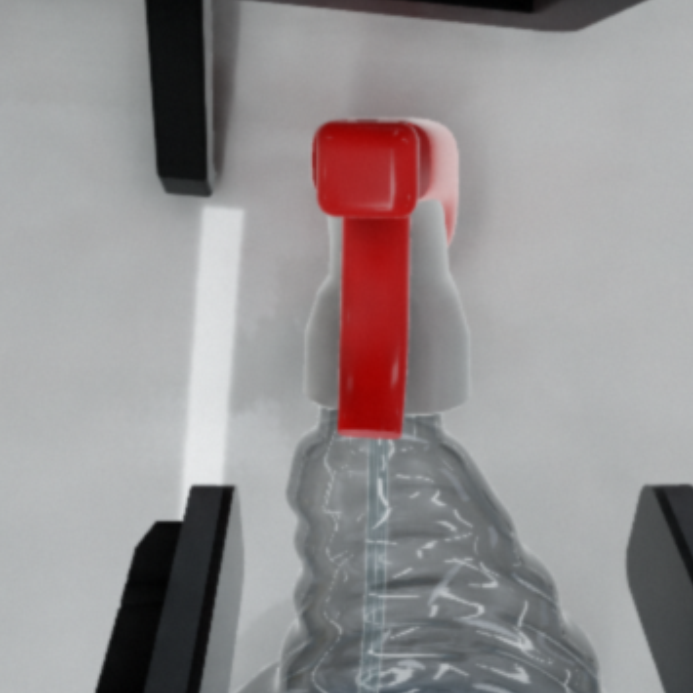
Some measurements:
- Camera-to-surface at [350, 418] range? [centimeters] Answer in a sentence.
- The camera is separated from the surface at [350, 418] by 15.0 centimeters.
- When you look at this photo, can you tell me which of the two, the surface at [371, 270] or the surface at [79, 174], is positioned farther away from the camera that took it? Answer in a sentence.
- Ranking the surface at [371, 270] and the surface at [79, 174] by depth, the farther comes out as the surface at [79, 174].
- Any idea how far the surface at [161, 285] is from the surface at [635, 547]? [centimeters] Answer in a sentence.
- As the crow flies, the surface at [161, 285] to the surface at [635, 547] is 13.0 centimeters.
